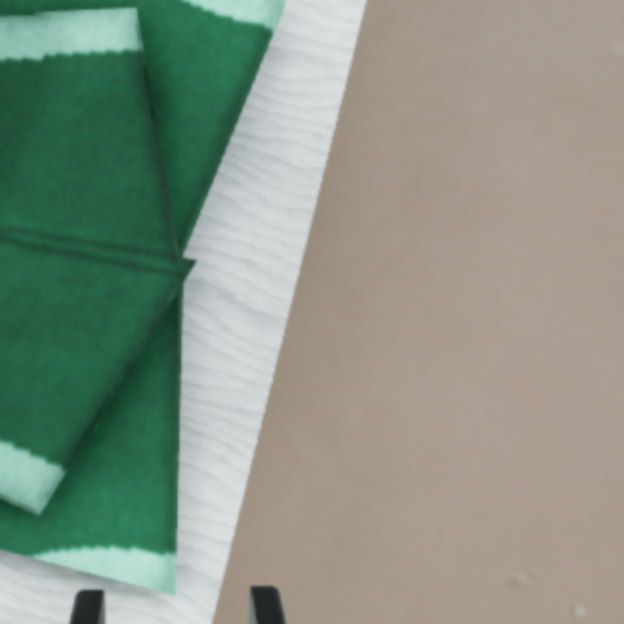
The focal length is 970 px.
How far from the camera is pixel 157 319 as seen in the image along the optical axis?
0.265m

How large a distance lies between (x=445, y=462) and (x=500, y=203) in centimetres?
10.5

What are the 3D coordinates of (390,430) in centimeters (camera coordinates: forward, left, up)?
(37.2, -2.9, -4.5)

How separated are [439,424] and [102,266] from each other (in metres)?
0.161

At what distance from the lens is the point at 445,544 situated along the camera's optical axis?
0.364 metres

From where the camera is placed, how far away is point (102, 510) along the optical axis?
0.255 meters

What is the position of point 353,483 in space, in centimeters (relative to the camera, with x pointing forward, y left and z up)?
(36.5, -1.5, -6.5)

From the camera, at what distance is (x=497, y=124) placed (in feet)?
1.327

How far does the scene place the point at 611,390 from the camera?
0.385m

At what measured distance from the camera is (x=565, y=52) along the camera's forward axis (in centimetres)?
41.5

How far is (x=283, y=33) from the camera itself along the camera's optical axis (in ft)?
0.991

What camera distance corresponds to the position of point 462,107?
1.327ft

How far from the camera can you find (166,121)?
282 mm

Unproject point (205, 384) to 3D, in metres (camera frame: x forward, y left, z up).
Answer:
(0.275, 0.031, -0.021)
